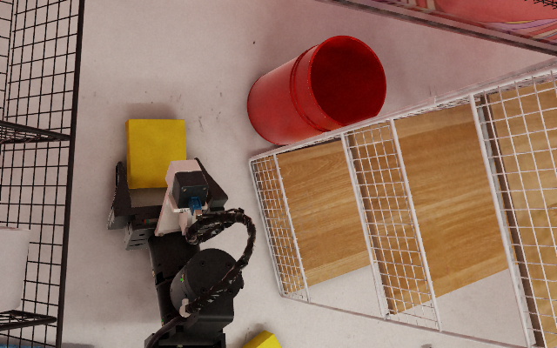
Please compute the straight-line distance between the surface at <371, 83> and the white wire shelf seen at <426, 199>. [millimeters]
175 millimetres

How far off is the surface at <22, 147> from whoever took this picture, in millimeters?
Roughly 630 millimetres from the viewpoint.

Taking depth into account, what's the distance between the surface at <479, 136> and the surface at <146, 182>, in millimeters?
About 408 millimetres.

Which of these is closer to the viewer: the surface at <146, 182> or the white wire shelf seen at <426, 199>?
It's the white wire shelf seen at <426, 199>.

